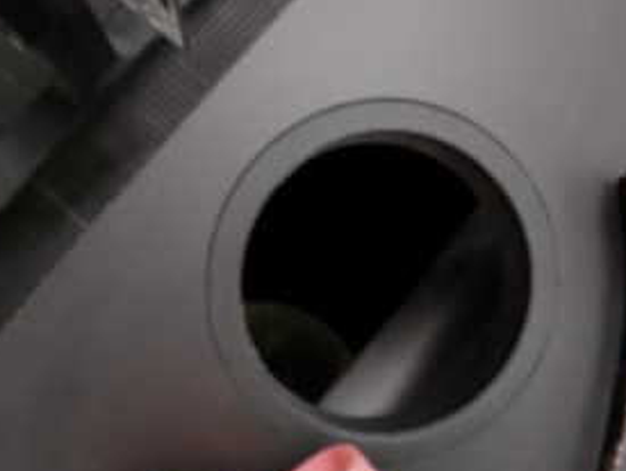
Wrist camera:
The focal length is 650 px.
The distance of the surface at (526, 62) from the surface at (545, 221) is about 4.1 cm.
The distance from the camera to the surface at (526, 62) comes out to 15.9 cm.
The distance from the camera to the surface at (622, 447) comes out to 14.4 cm.
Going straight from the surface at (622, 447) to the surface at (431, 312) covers 12.1 cm.
